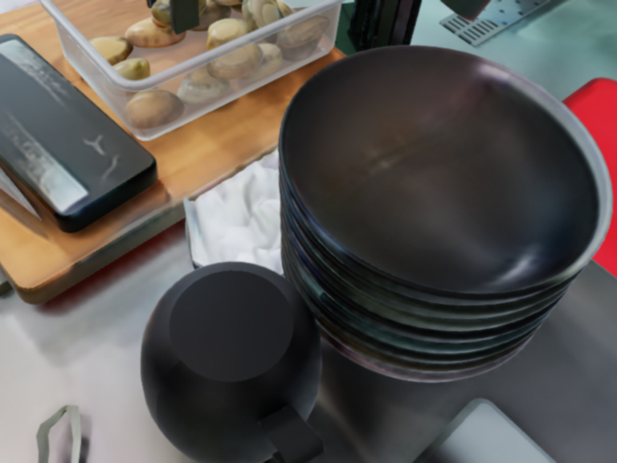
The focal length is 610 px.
> How far are the black round container located at [213, 366] and the surface at [390, 43] from each other? Roughly is fine. Say it as you would aloud.
Fifty-two inches
> Is the surface at [485, 253] nearer the camera than the black round container located at [213, 366], or is it the reverse?
The black round container located at [213, 366]
> Say whether the surface at [136, 27] sits closer to the lens than the surface at [443, 214] does. Return a boolean.
False
> Estimate depth: the surface at [244, 111]. Roughly is fine. Say it as you would aloud.
Twenty-three inches
